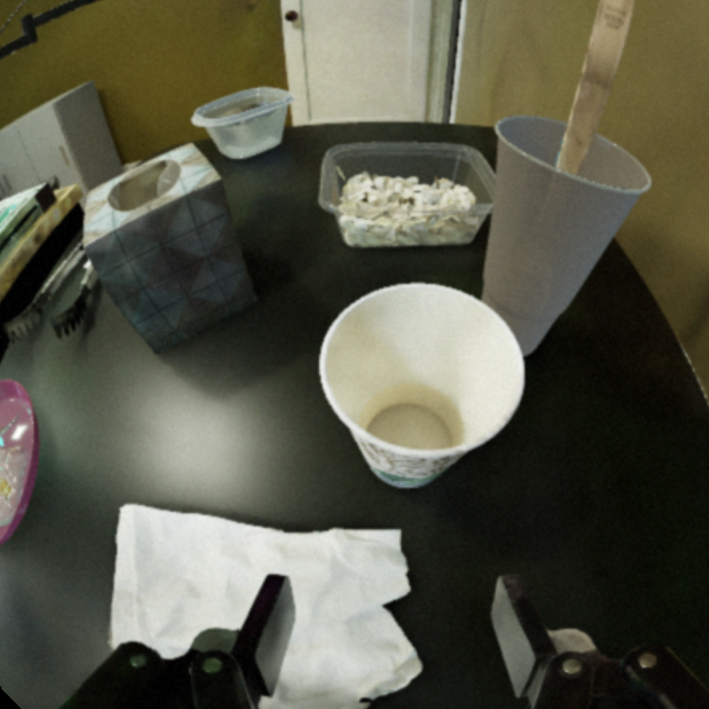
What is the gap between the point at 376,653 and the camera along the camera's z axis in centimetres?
16.4

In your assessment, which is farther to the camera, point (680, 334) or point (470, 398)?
point (680, 334)

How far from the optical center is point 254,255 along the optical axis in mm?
375

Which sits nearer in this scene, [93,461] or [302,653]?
[302,653]

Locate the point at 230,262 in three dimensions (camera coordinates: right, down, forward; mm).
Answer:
(-104, -75, 284)

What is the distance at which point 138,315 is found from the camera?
10.47 inches

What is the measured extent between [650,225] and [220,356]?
48.2cm

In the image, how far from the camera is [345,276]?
34.7 centimetres

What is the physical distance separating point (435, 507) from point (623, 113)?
1.659 feet

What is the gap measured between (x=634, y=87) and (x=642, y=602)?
1.763 ft

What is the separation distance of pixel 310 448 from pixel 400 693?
17.9cm

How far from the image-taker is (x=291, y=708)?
143 millimetres

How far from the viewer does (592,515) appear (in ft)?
0.661

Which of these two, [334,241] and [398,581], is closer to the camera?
[398,581]

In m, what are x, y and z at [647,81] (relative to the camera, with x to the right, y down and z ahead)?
(0.333, -0.319, 0.235)

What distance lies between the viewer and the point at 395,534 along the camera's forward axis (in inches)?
8.30

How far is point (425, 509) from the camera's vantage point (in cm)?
22.1
